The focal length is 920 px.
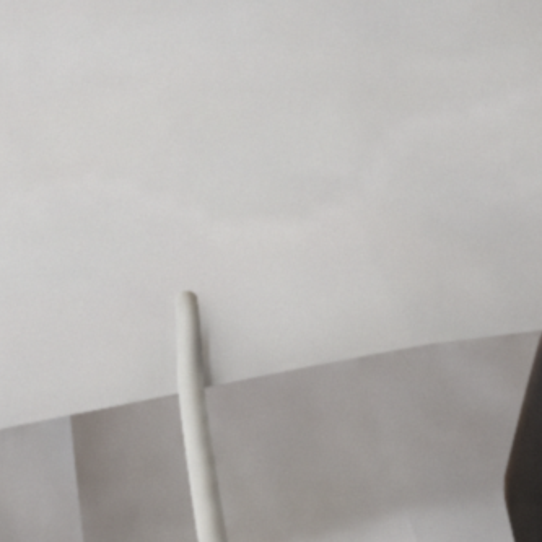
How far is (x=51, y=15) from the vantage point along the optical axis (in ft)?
0.765

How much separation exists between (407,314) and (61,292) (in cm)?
6.1

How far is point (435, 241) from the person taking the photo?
157mm

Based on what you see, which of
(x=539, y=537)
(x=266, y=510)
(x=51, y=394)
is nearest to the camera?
(x=539, y=537)

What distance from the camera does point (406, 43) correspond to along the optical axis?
7.99 inches

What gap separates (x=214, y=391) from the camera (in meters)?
0.296

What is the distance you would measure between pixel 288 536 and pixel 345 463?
29 millimetres

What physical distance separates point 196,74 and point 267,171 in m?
0.040

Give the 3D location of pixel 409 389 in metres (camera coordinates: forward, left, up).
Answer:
(0.282, -0.042, -0.036)

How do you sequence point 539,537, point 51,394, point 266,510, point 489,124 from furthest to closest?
point 266,510 > point 489,124 > point 51,394 > point 539,537

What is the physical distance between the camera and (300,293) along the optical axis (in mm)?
153

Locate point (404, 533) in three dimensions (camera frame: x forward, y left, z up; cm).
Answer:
(23.1, -3.4, -6.6)

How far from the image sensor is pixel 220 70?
203 mm

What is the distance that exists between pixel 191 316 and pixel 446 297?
0.042 meters

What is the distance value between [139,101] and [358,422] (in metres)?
0.121

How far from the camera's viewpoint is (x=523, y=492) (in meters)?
0.079

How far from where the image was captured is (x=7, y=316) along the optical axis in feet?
0.525

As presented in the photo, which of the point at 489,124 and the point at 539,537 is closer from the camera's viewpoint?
the point at 539,537

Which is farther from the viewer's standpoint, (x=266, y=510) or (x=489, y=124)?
(x=266, y=510)

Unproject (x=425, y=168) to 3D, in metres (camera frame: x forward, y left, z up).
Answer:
(0.170, -0.028, 0.019)

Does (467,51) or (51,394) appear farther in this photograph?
(467,51)

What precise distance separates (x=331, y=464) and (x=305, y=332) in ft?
0.390

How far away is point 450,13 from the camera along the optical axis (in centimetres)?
21.1
